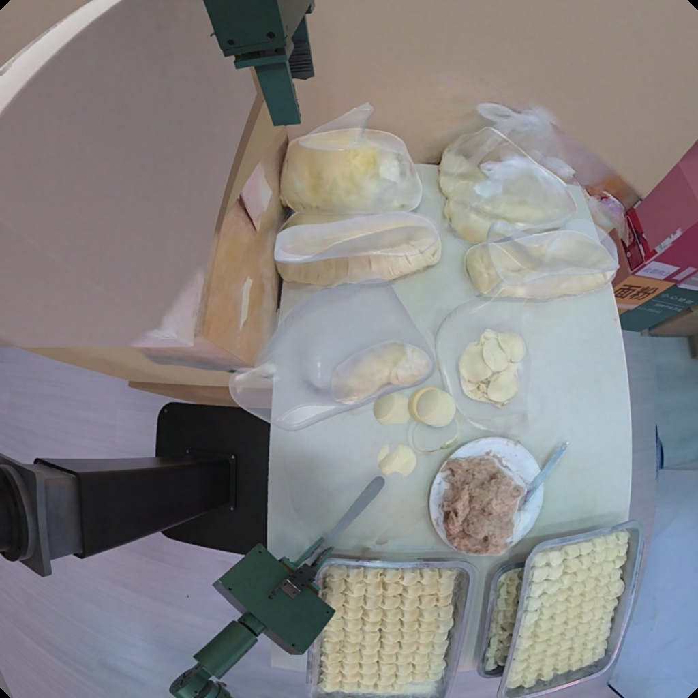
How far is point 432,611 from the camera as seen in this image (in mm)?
480

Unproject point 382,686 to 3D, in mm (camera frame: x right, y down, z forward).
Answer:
(68, 682, 428)

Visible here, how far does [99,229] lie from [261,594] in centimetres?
43.8

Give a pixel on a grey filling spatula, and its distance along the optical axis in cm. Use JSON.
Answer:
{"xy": [372, 489], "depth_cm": 54.5}

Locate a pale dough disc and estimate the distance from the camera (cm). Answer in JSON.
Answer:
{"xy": [387, 407], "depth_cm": 60.8}

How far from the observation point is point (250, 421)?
0.958 m

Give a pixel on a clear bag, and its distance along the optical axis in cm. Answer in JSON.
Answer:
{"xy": [350, 358], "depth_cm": 52.4}

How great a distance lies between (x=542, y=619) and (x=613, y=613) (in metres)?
0.206

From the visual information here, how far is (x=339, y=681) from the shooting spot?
445mm

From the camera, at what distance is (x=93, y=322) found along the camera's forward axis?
20.7 centimetres

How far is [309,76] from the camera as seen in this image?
0.261 metres

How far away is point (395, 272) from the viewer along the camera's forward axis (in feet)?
2.074

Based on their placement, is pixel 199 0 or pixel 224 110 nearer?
pixel 199 0

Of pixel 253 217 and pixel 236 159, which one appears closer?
pixel 236 159

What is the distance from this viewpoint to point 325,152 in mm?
633

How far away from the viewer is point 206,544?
863 mm

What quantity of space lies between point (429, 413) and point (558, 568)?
0.407m

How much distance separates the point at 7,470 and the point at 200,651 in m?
0.336

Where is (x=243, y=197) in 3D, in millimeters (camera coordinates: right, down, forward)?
(-158, -227, 451)

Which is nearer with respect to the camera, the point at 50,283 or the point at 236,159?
the point at 50,283
